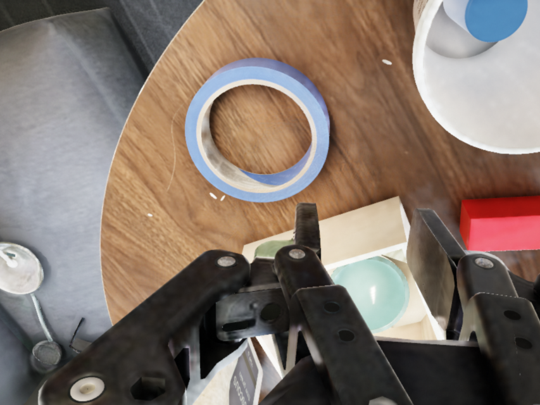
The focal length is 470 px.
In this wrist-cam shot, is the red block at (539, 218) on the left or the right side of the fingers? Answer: right
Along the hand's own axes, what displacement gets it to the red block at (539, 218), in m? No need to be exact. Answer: right by 0.14 meters, down by 0.06 meters and forward by 0.14 meters
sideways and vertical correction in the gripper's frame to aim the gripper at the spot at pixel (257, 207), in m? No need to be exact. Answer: left by 0.05 meters and down by 0.07 meters
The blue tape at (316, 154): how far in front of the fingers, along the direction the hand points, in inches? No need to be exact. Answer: around 6 inches
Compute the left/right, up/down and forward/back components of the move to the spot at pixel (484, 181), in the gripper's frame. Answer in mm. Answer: right by 116 millimeters, down by 43 millimeters and forward by 168 millimeters
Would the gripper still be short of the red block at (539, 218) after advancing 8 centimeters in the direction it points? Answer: yep
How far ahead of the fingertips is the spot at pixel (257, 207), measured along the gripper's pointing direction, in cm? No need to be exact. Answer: around 19 centimeters
